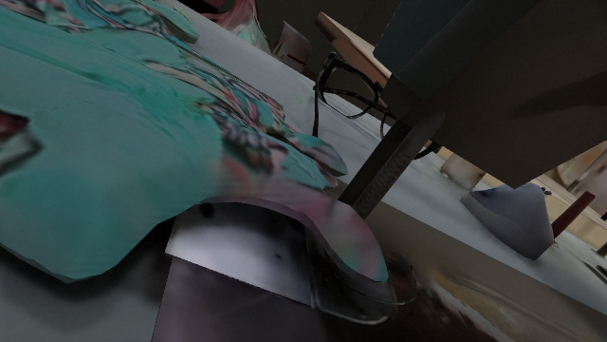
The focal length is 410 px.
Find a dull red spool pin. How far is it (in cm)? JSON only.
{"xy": [577, 209], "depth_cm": 44.9}
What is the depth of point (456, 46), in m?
0.123
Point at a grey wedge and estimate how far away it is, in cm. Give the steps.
Pixel: (499, 211)
Endpoints: (493, 234), (540, 187)
Size in pixels = √((540 − 493)² + (234 − 187)²) = 66 px
True size ≈ 5.7 cm
Depth = focal length × true size / size in pixels = 410 × 5.7 / 66 = 35.4 cm
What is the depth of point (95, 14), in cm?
19.6
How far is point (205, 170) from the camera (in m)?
0.129
